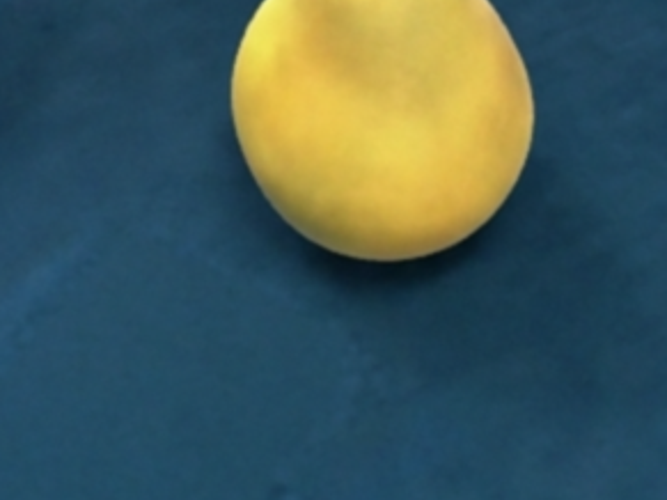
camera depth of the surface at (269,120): 12.3 inches
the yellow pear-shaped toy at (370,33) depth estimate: 11.3 inches
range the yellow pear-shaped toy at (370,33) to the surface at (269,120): 1.4 inches
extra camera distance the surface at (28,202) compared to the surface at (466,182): 2.2 inches
